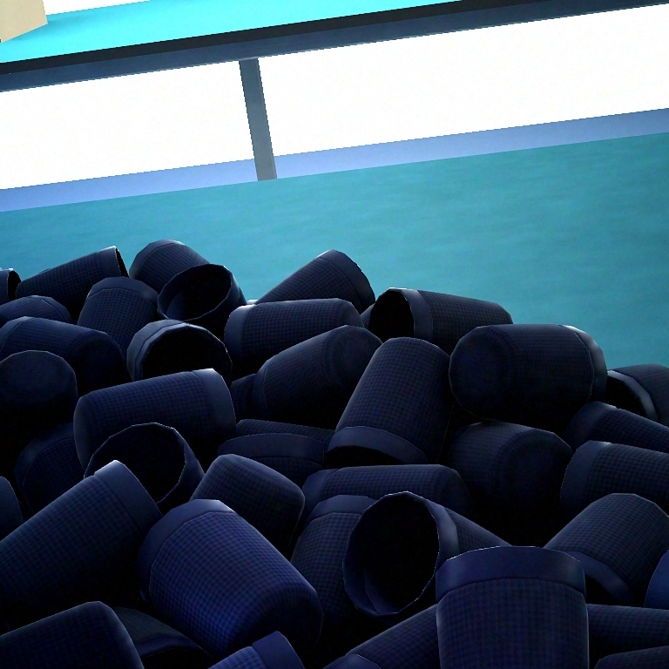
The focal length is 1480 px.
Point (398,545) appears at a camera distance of 0.427 m.
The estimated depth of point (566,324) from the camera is 0.812 m.
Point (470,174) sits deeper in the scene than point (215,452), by 0.723 m.
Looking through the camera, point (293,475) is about 0.478 m away.
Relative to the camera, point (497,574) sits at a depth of 0.340 m.
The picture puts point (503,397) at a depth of 0.479 m.
